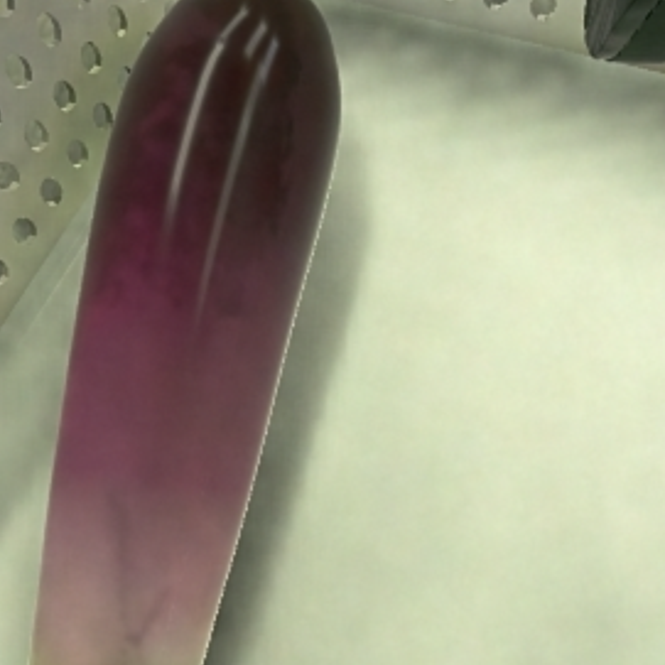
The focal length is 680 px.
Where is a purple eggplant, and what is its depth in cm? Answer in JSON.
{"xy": [175, 487], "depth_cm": 10.7}
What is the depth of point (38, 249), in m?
0.156
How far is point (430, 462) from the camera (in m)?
0.129
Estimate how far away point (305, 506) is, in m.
0.129
